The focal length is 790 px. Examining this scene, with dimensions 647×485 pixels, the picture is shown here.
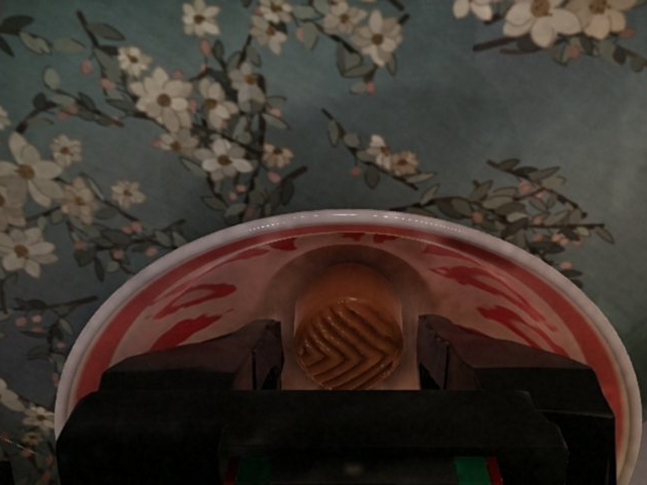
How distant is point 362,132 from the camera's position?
0.622ft

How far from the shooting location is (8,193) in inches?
7.90

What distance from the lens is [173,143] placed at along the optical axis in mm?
192

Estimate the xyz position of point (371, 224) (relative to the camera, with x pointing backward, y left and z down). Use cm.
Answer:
(-13.8, -0.8, -0.3)

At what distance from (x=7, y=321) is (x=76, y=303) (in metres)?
0.022

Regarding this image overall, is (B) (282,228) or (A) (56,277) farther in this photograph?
(A) (56,277)

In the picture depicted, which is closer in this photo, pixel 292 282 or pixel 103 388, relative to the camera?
pixel 103 388

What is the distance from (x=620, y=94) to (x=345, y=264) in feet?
0.258

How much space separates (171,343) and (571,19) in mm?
117

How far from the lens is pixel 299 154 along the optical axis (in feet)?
0.633

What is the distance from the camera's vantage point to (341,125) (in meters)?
0.189

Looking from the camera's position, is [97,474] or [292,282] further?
[292,282]

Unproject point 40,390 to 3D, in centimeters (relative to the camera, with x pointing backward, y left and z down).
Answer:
(-23.9, 8.5, 4.4)

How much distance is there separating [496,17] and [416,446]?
107mm

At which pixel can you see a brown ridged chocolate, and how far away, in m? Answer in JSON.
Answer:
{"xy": [365, 310], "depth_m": 0.192}

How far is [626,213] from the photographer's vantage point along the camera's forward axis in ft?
0.662

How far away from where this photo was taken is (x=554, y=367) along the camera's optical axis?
0.123 metres

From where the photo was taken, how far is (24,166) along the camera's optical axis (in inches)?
7.73
